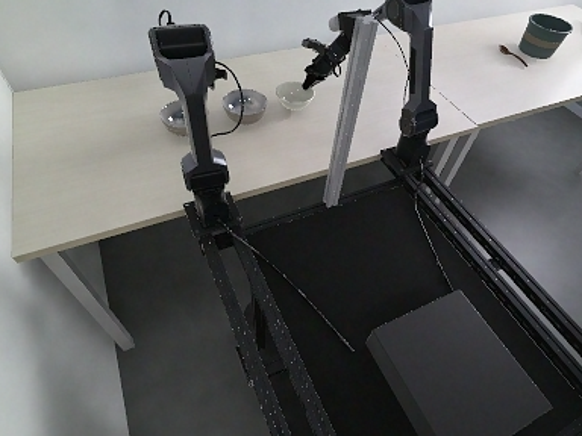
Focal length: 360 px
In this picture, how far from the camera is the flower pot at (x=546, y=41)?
157 centimeters.
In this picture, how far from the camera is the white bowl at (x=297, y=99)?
129 centimeters.
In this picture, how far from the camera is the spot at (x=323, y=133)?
120 centimeters.
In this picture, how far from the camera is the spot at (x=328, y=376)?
73 centimeters.
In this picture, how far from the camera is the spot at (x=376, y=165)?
223 centimeters.
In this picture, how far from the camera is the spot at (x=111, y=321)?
128 centimeters.
